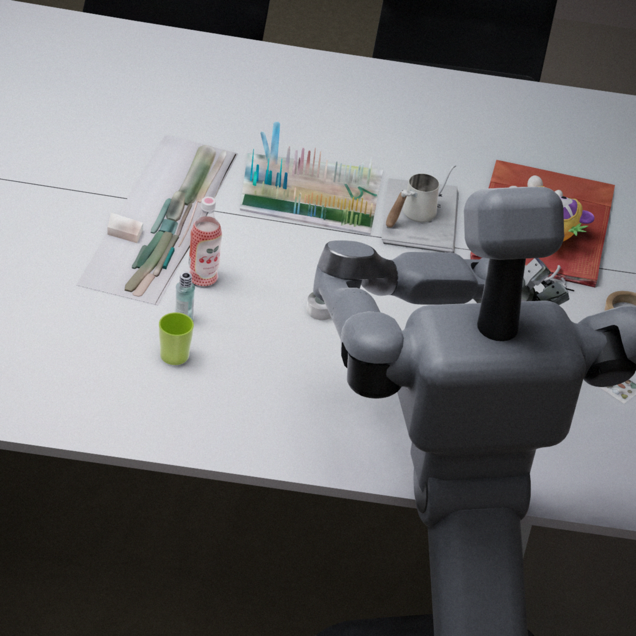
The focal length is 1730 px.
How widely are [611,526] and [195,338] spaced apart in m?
0.961

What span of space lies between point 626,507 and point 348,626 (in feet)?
2.300

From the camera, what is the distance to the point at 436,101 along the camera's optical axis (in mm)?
4438

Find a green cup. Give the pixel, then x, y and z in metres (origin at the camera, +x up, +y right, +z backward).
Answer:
(177, 325), at (-0.016, -0.295, -3.628)

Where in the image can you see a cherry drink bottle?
(200, 244)

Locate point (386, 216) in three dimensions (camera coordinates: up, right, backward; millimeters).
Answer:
(237, 161, -4040)

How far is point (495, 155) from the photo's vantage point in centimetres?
428.6

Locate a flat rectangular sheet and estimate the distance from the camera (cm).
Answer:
(187,164), 413.7 cm

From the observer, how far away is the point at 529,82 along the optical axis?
454.3 cm

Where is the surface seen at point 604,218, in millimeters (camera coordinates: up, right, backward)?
(237, 684, -4124)

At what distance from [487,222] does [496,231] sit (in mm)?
22

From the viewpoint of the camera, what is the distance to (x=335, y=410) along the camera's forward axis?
3.568 metres

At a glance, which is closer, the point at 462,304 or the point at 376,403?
the point at 462,304

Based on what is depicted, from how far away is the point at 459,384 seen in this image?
9.838 ft

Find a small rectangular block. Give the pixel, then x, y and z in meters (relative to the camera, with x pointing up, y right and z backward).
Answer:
(116, 227), at (0.204, -0.455, -3.901)

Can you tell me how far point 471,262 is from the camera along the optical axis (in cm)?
353.3

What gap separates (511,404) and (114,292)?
1.086 m

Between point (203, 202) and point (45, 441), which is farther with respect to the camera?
point (203, 202)

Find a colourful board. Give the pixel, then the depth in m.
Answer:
(336,198), 4.084 m

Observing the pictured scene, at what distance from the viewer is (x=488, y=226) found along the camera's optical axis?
9.430 ft

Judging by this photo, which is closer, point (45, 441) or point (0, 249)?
point (45, 441)

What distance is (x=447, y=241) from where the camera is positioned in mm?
3989
